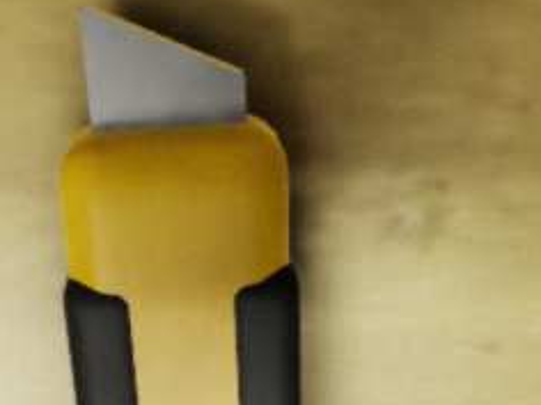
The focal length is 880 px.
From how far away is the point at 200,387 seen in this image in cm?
11.9

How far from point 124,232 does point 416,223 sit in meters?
0.045

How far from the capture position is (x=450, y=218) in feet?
0.434

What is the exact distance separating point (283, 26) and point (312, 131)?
15 millimetres

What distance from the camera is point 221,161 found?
11.0 cm

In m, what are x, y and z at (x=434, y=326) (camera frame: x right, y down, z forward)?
(0.025, 0.019, 0.138)

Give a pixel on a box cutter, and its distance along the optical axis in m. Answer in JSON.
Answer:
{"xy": [195, 294], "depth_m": 0.115}

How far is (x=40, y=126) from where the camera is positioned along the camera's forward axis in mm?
122

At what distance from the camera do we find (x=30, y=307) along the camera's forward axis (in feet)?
0.428

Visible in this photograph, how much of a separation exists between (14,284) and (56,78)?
1.25 inches

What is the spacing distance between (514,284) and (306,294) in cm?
3.1

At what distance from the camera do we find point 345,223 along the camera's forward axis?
131 millimetres

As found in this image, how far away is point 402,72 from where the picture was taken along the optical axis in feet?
0.409

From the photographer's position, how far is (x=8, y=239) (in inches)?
4.98

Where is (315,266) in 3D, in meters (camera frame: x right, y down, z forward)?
(0.007, 0.010, 0.133)
